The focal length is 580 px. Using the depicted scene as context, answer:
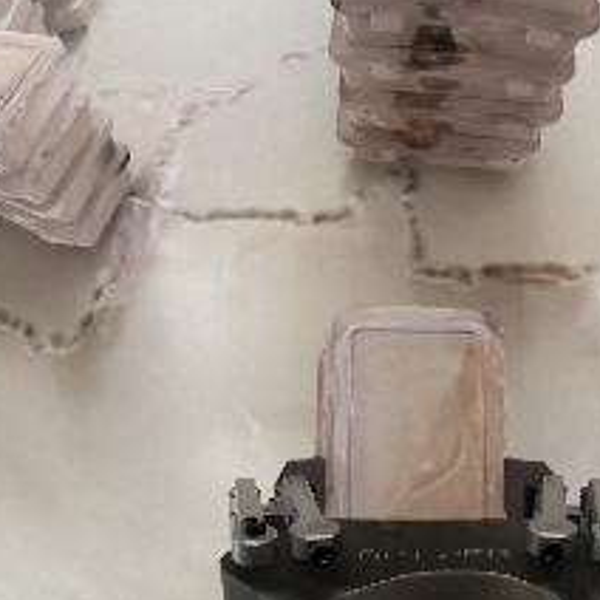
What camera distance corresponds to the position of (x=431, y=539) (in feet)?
0.401

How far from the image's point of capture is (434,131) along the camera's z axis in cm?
29.5

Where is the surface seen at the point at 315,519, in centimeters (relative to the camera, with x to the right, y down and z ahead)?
(0.3, 4.8, 12.2)

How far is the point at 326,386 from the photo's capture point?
0.214 m

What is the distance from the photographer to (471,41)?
0.744 ft

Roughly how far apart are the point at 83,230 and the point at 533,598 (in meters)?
0.298

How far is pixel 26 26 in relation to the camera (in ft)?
1.121

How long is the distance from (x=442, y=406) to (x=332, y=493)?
52 millimetres

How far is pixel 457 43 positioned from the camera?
0.231 m

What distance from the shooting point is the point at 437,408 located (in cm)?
20.5

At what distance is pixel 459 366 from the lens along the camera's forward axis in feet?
0.684

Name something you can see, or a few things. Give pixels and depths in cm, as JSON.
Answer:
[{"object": "lidded box", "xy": [72, 108], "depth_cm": 26.5}]

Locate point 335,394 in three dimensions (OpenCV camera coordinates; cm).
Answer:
(1.3, 3.5, 21.2)
